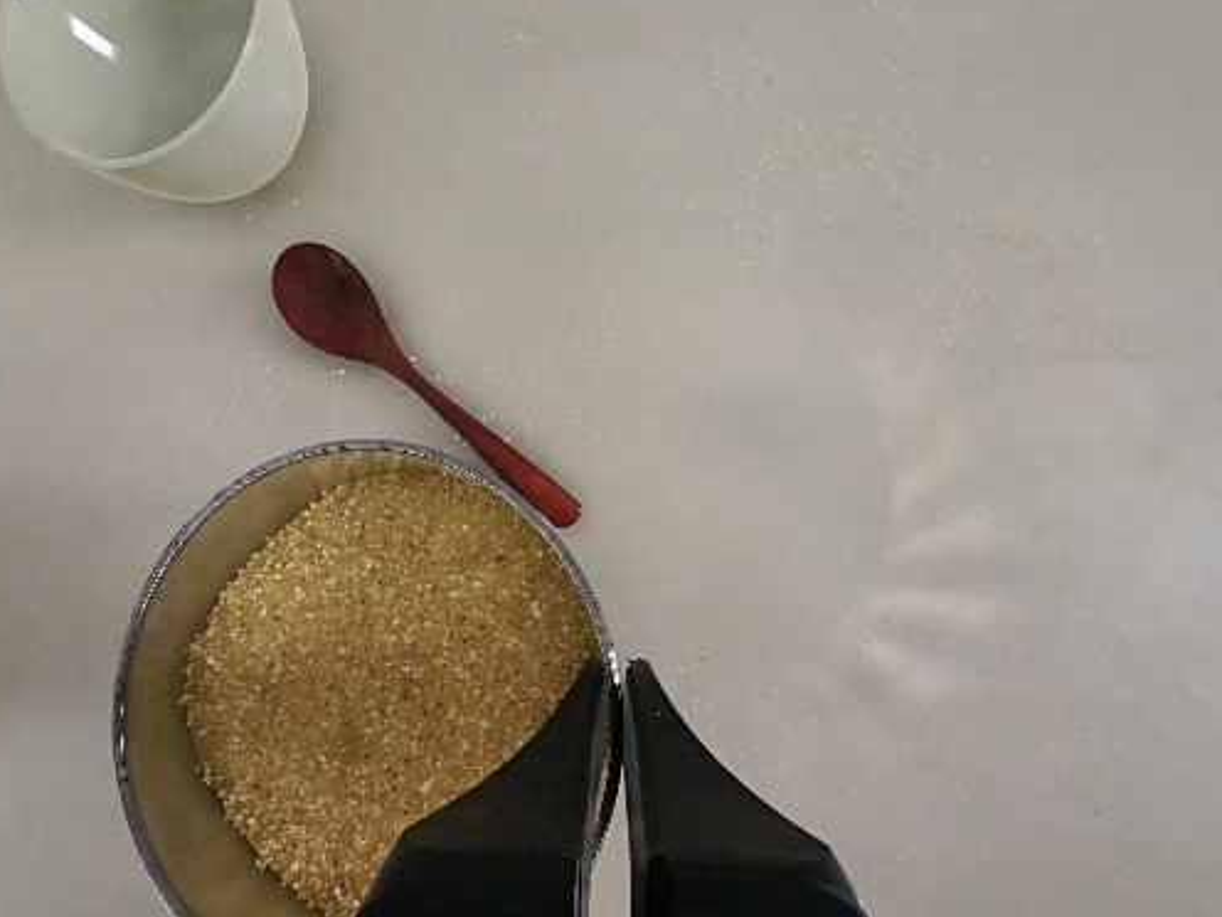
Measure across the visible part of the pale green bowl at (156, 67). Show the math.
Actual span ≈ 12.1 cm
Edge pixels: (0, 67), (304, 67)
Span in pixels = 304 - 0 = 304 px
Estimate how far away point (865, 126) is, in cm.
19.3
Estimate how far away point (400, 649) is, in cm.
14.3
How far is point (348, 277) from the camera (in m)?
0.214
